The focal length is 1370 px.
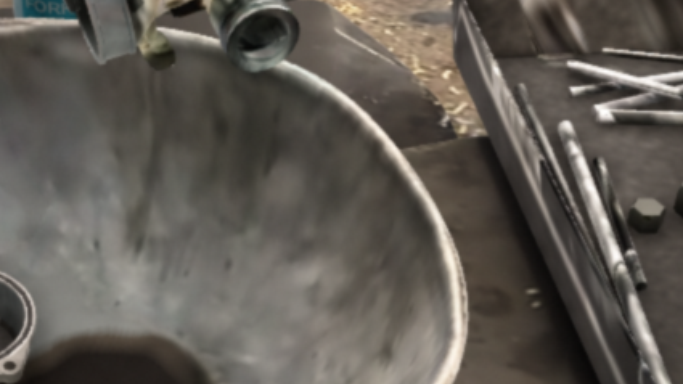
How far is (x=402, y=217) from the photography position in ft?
1.55

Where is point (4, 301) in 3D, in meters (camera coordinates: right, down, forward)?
(-0.131, 0.042, 0.523)

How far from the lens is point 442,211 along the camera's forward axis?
623 mm

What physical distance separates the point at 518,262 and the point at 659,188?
0.08m

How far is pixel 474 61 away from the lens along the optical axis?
667 mm

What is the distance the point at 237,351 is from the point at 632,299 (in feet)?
0.54

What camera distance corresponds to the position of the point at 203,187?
0.54m

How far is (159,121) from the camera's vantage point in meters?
0.54

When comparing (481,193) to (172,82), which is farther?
(481,193)

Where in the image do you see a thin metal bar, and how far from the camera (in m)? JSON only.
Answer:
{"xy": [630, 53], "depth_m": 0.719}

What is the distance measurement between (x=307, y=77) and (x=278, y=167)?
3.8 centimetres

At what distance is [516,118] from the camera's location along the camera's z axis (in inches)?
23.76

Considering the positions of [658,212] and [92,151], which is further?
[658,212]

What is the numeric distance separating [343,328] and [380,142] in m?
0.07

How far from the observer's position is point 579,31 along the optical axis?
715mm

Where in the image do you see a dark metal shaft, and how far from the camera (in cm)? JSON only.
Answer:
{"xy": [635, 262], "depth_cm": 58.4}

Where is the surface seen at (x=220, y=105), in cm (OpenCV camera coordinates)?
(-4.7, -3.4, 53.1)

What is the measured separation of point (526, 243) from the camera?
0.61m
